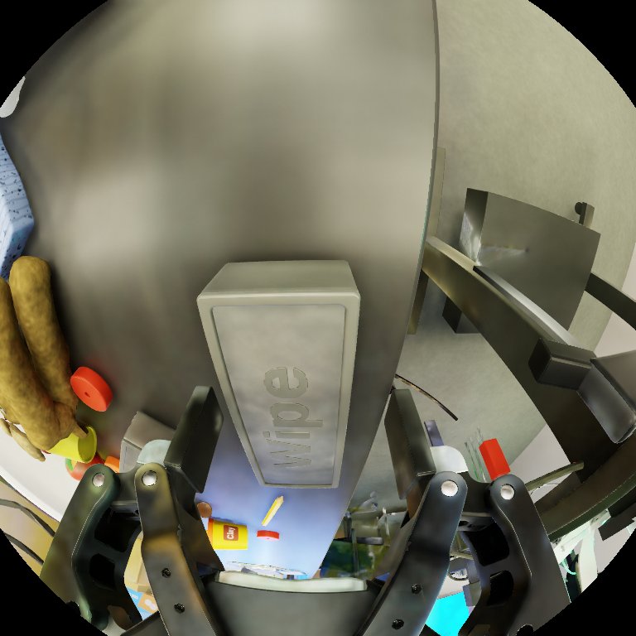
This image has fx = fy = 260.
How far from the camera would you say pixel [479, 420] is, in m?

Depth: 1.355 m.

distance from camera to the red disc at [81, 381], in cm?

It's 11.7 cm away.

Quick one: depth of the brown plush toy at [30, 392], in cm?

It's about 8.0 cm away.

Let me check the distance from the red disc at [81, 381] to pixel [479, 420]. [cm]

About 180.7 cm.

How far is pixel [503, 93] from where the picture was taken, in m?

0.504 m or so.

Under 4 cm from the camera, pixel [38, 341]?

no

